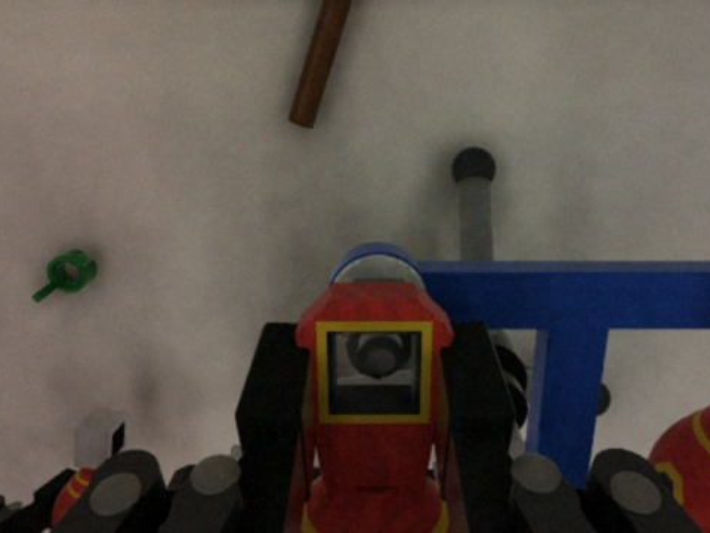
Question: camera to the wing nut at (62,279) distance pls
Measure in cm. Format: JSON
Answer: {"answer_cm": 26}

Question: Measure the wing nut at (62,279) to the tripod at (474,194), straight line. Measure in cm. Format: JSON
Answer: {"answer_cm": 19}

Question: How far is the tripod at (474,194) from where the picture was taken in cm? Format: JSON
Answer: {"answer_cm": 22}

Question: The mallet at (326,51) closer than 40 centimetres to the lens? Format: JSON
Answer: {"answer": true}

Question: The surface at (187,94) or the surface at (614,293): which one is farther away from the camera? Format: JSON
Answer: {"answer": "surface at (187,94)"}

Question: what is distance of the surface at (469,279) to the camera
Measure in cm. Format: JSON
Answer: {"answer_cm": 11}

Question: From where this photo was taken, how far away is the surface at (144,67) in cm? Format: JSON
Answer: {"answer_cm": 24}

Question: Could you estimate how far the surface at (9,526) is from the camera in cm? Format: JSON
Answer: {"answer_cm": 23}

